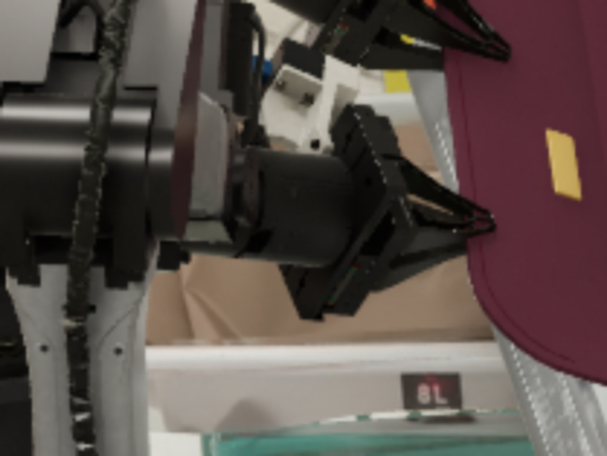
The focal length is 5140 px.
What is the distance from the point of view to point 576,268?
2681 mm

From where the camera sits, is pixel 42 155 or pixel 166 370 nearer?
pixel 42 155

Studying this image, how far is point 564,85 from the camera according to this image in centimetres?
279.5

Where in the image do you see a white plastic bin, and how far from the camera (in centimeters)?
(332,376), 301.2 centimeters

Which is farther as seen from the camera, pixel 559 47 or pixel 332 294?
pixel 559 47

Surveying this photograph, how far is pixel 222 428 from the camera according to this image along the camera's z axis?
3.04 m

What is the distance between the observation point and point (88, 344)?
227.0 centimetres

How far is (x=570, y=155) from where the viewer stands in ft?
9.01

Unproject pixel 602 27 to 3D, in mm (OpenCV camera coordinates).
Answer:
(165, -111, 2844)

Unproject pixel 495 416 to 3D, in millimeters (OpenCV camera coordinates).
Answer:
(114, 112, 3054)

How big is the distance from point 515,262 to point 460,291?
0.44 meters

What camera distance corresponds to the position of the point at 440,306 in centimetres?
309.8

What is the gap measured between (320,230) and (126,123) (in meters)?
0.37

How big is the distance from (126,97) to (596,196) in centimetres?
53.8

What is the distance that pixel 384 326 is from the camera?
308.3cm

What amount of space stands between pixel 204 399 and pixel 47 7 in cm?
77.5

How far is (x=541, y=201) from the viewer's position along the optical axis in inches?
106.62

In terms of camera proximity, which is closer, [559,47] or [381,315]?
[559,47]
